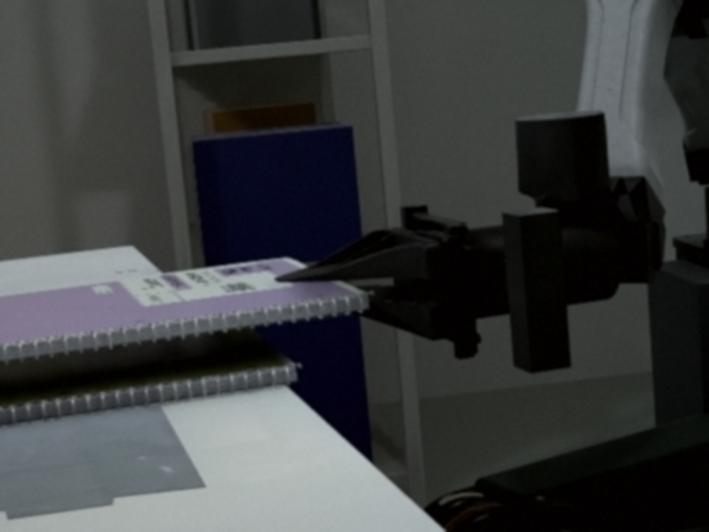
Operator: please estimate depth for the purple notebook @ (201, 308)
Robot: 0.82 m
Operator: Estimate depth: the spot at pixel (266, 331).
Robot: 2.71 m
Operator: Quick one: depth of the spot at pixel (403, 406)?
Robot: 2.71 m
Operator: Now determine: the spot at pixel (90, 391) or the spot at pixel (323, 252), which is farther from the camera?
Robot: The spot at pixel (323, 252)
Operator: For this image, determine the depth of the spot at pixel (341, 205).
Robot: 2.71 m
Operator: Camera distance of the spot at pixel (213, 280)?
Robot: 0.93 m
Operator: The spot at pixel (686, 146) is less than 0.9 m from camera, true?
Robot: No
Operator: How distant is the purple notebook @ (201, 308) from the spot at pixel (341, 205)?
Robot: 1.90 m
